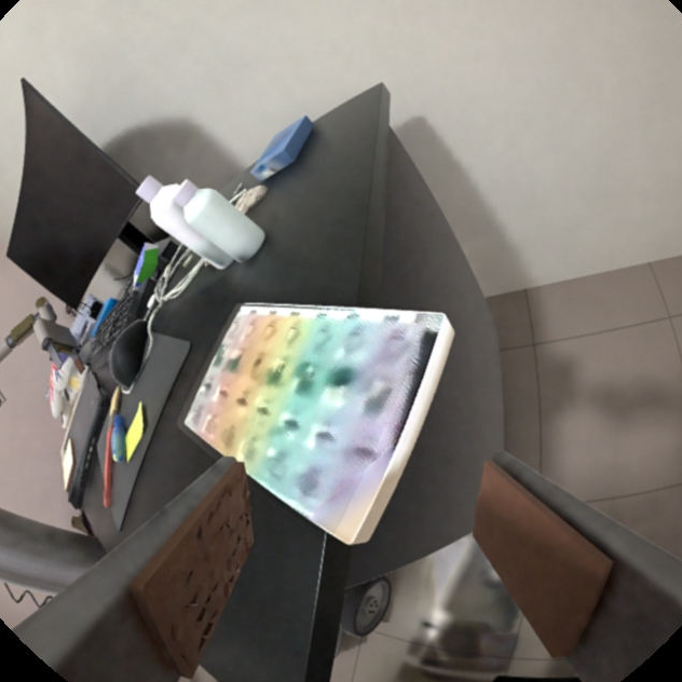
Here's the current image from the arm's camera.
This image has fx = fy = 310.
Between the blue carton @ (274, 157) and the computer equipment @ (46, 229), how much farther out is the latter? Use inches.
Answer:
8.3 inches
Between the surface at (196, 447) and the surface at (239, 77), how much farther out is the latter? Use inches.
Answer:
7.4 inches
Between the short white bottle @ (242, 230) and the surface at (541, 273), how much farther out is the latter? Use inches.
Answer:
19.7 inches
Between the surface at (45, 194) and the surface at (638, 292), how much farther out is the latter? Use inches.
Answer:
4.8 inches
